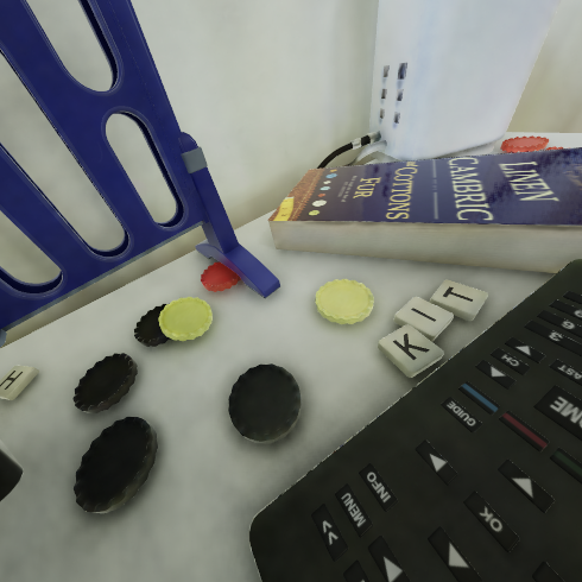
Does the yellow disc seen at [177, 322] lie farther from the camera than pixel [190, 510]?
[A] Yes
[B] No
A
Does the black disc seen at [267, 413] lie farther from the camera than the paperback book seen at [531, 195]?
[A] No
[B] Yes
A
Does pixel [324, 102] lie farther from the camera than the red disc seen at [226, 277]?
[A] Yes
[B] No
A
